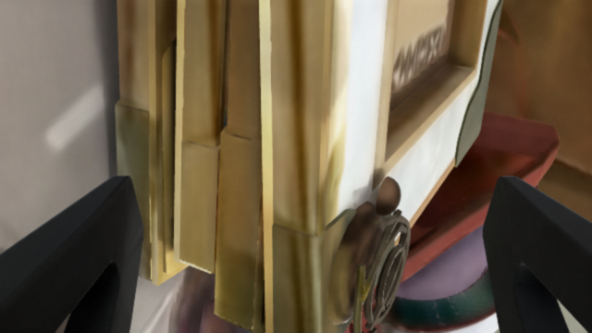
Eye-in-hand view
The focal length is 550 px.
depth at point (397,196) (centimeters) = 14.2
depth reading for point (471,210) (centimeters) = 28.8
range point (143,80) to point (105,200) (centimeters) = 7.7
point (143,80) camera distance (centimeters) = 15.2
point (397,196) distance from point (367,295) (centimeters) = 2.8
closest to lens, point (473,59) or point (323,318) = point (323,318)
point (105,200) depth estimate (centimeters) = 8.2
